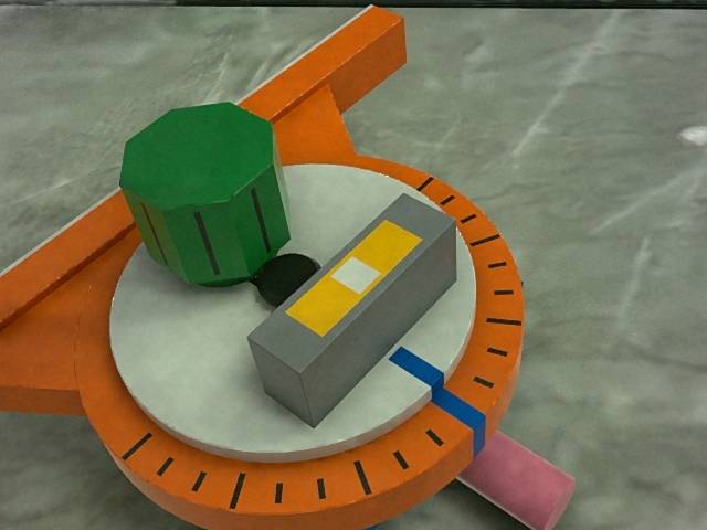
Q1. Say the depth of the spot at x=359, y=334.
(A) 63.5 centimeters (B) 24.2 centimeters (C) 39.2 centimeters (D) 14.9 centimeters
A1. D

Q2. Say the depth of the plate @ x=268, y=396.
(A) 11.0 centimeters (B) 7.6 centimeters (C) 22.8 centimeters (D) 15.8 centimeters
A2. D

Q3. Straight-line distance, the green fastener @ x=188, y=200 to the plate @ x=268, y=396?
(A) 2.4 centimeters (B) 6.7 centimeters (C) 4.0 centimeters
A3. C

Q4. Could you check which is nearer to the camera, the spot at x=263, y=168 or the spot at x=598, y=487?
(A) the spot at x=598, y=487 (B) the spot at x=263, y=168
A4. B

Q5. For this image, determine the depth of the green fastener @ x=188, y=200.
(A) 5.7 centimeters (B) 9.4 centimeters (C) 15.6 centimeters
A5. C

